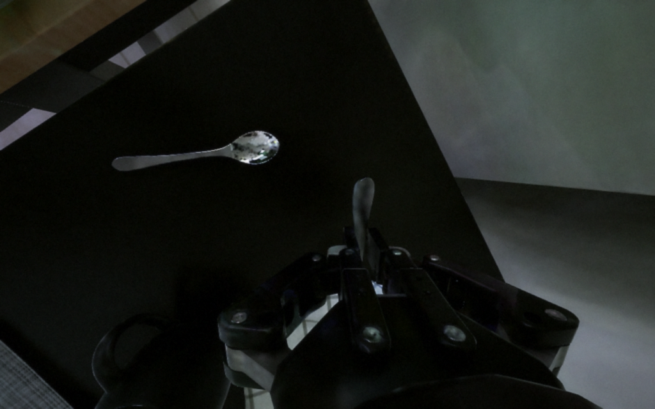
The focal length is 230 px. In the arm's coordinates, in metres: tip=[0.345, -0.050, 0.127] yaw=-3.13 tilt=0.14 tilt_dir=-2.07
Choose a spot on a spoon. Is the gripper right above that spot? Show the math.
Spoon: at (248, 146)
Where the gripper would land: (338, 211)
Offset right in the picture ≈ -0.101 m
Offset up in the picture ≈ 0.074 m
Picture right, in the arm's axes = (cos(yaw), sin(yaw)) = (cos(-3.13), sin(-3.13)) = (-1.000, -0.012)
Picture up, in the arm's axes = (-sin(yaw), cos(yaw)) = (0.012, -1.000)
Move = offset right × picture right + offset up × picture up = -0.101 × (-1.000, -0.012) + 0.074 × (0.012, -1.000) = (0.102, -0.073) m
Target = tip + move = (0.345, -0.050) + (0.102, -0.073) = (0.447, -0.123) m
Length of the move = √(0.102² + (-0.073)²) = 0.125 m
Lined up (within 0.02 m)? 0.125 ≥ 0.02, so no
